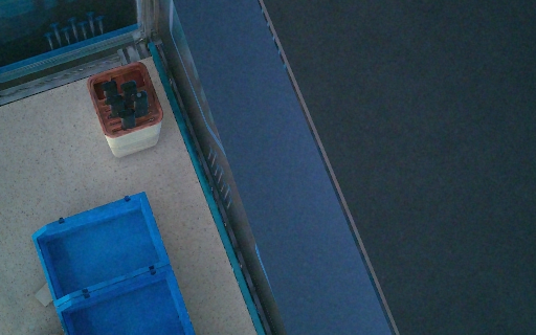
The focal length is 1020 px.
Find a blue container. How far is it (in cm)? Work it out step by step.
Position in the image: (101, 260)
Endpoints: (43, 268), (157, 227)
Apparent span = √((157 − 43)² + (268 − 227)²) = 121 px
True span ≈ 24.2 cm
Depth = focal length × true span ÷ apparent span = 1020 × 24.2 ÷ 121 = 204.0 cm
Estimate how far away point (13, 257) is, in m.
2.06
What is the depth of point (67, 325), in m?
1.99
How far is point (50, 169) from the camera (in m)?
2.11
